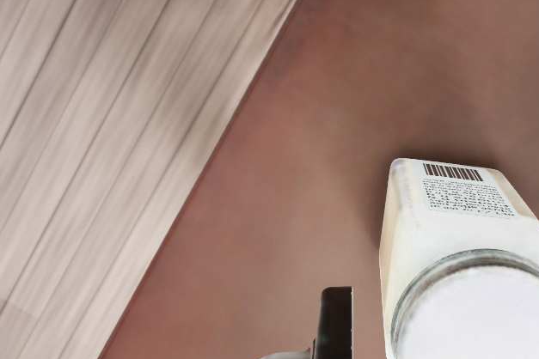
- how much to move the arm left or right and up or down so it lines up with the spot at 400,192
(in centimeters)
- Slide 1.7 centimeters to the left and 1.3 centimeters up.
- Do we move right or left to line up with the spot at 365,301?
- Pretty sure it's left.
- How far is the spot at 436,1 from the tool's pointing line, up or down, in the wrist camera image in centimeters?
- Roughly 6.9 centimeters up.
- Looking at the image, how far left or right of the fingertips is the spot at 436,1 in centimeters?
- Close to 0.3 centimeters to the left.
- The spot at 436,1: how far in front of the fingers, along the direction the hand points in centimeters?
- That'd be 10.1 centimeters.
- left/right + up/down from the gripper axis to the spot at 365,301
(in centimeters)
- To line the gripper up with the spot at 365,301 in its own frame, it should move 2.7 centimeters to the left and 4.4 centimeters down.
